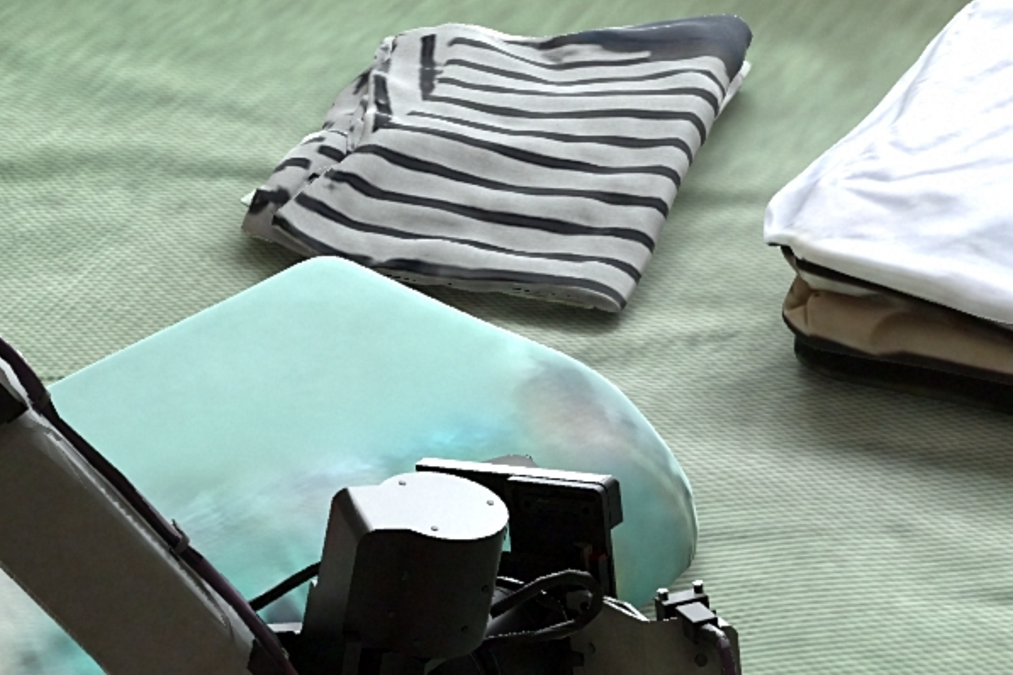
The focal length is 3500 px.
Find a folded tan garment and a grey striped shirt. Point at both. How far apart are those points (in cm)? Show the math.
Folded tan garment: at (937, 350), depth ≈ 204.6 cm
Grey striped shirt: at (599, 146), depth ≈ 232.1 cm
Offset in the image plane ≈ 21.0 cm
Depth offset = 232.1 − 204.6 = 27.5 cm
Distance = √(offset in the image plane² + depth offset²) = √(21.0² + 27.5²) = 34.6 cm
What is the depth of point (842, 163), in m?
2.14
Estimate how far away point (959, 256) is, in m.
2.04
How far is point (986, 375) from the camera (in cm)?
203.7
